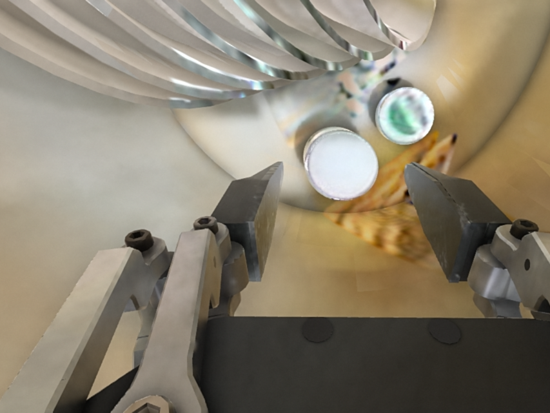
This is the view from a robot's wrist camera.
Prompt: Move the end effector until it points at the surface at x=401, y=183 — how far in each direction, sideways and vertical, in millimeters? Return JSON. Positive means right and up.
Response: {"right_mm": 40, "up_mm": -30}

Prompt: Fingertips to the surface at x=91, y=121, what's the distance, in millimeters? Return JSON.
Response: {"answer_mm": 114}

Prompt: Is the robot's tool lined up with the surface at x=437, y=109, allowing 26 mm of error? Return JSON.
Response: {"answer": false}

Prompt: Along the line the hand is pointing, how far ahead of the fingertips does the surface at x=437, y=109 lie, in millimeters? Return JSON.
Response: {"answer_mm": 57}

